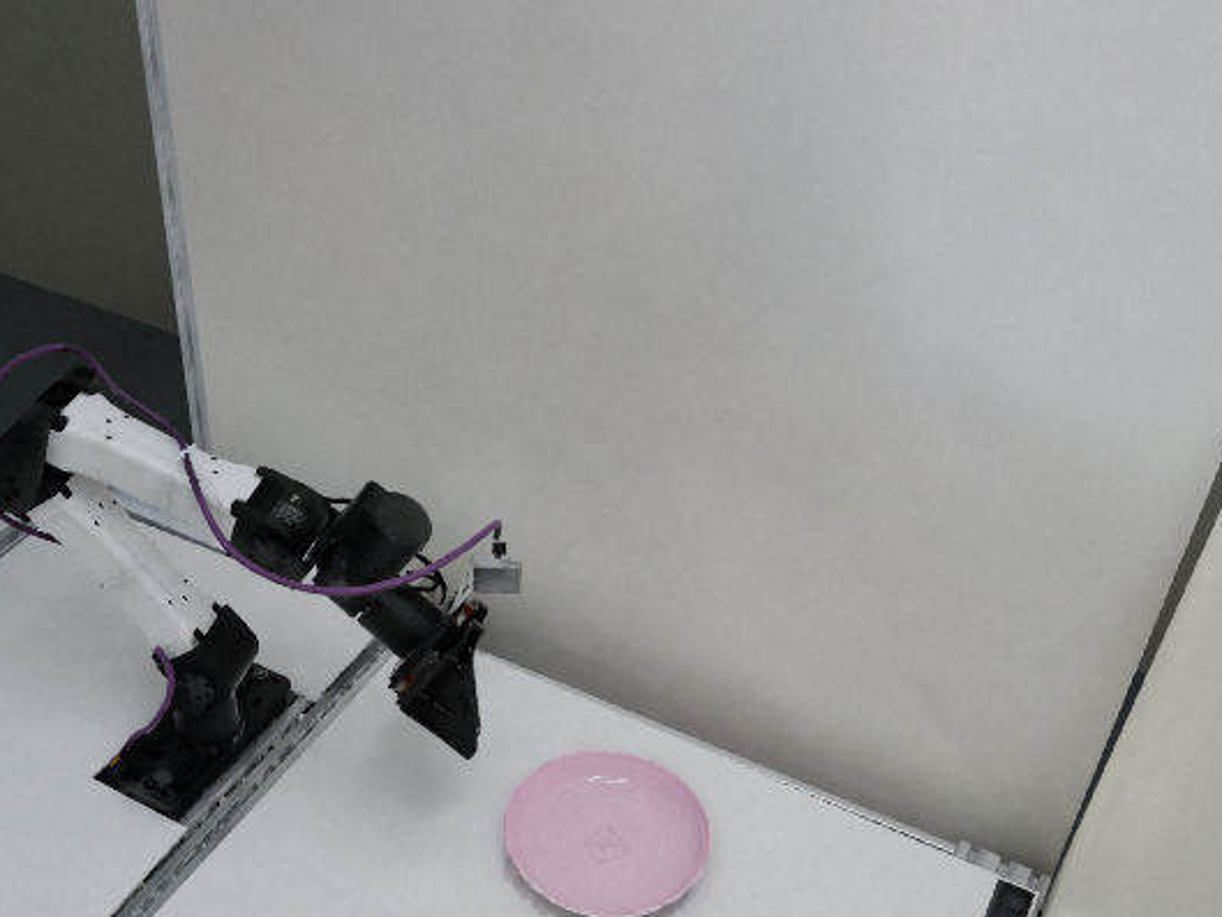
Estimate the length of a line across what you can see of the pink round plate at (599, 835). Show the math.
Real size ≈ 19.8 cm
Edges: (504, 835), (711, 835)
Size in the image = 711 - 504 = 207 px
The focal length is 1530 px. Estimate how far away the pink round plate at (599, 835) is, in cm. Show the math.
Depth = focal length × real size / size in the image = 1530 × 19.8 / 207 = 146.3 cm
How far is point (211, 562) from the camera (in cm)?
178.4
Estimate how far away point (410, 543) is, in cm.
128.7
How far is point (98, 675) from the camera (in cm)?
163.8
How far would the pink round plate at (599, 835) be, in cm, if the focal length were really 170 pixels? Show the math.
Depth = focal length × real size / size in the image = 170 × 19.8 / 207 = 16.3 cm
